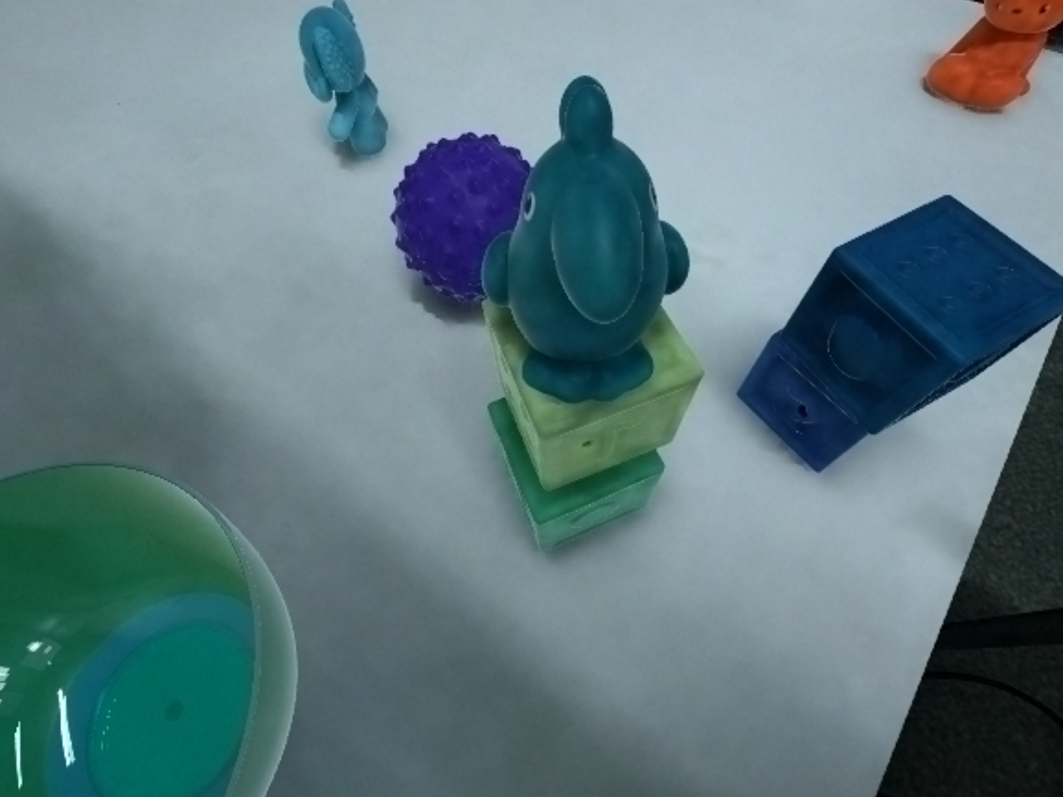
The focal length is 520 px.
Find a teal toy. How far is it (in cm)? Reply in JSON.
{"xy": [596, 212], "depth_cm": 9.8}
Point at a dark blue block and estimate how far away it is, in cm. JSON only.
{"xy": [872, 350], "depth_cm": 18.0}
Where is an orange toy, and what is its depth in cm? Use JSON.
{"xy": [959, 78], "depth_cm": 36.9}
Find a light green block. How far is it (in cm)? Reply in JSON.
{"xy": [615, 438], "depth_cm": 17.3}
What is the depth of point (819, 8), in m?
0.452
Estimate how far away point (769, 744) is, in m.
0.197
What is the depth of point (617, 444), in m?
0.179
